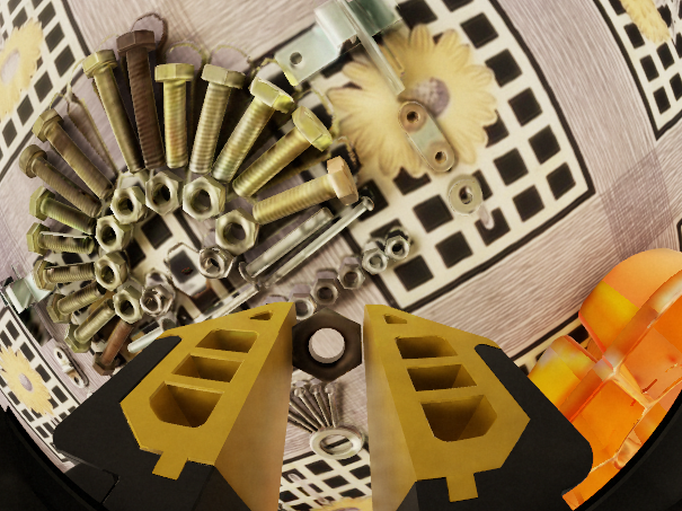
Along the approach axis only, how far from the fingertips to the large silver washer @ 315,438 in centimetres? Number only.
1.9
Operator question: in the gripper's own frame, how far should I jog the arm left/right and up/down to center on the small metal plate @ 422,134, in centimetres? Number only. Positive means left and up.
-3.6, +3.4
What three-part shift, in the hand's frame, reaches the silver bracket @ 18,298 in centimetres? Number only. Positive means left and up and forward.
+19.4, -4.6, +3.1
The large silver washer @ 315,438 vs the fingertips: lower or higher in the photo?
lower
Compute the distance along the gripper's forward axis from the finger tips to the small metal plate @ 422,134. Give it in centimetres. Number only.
6.7
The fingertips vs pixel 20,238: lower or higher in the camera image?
lower
